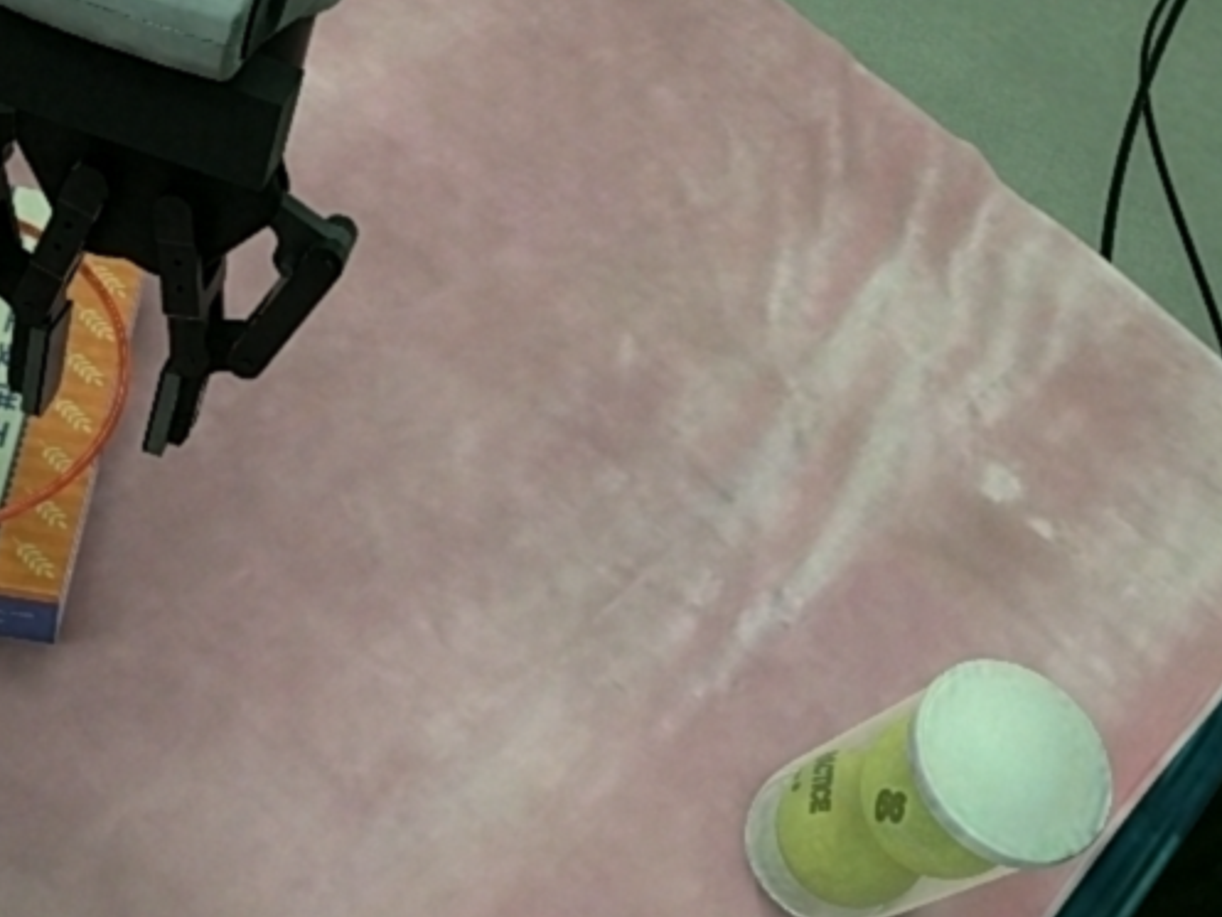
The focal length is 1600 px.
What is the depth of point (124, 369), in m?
0.56
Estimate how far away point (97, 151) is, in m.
0.48
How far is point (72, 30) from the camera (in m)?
0.38
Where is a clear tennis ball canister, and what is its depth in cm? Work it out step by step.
Location: (864, 844)
Opposite edges: (821, 747), (906, 911)
Apparent span = √((906 - 821)² + (911 - 747)²) = 185 px
Real span ≈ 7.1 cm
Depth = focal length · real span / apparent span = 1600 · 7.1 / 185 = 61.4 cm
